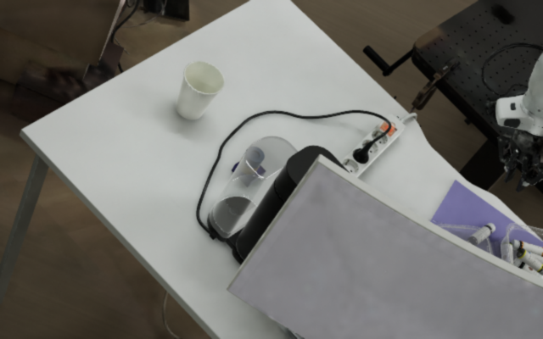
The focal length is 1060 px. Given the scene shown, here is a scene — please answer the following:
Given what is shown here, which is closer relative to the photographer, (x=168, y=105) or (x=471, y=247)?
(x=471, y=247)

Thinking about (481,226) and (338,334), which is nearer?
(338,334)

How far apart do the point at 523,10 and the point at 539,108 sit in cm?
84.1

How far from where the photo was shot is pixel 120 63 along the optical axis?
3262mm

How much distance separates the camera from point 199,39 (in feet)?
7.876

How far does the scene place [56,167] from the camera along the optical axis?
2072 mm

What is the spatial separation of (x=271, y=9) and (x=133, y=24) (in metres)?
0.945

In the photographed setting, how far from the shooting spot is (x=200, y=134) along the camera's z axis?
7.365ft

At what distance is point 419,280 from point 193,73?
78.5 centimetres

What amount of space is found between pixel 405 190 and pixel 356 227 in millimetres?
736

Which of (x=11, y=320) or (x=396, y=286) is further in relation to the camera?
(x=11, y=320)

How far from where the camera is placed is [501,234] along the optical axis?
94.10 inches

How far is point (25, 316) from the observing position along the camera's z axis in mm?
2677

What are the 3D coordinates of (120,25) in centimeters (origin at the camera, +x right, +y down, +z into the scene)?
(-47.0, -44.9, 332.0)

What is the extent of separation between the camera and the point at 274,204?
194.1 cm

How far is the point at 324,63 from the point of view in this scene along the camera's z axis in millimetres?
2500

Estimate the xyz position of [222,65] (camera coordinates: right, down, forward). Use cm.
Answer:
(-10.9, -23.3, 238.0)
